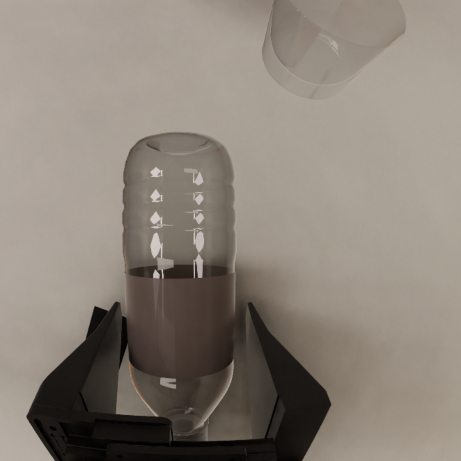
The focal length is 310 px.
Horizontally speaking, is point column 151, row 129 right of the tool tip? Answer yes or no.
No
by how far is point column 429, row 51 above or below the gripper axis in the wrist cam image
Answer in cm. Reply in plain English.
Move 19.4cm up.
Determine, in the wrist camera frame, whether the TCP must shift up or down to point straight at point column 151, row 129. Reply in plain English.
Up.
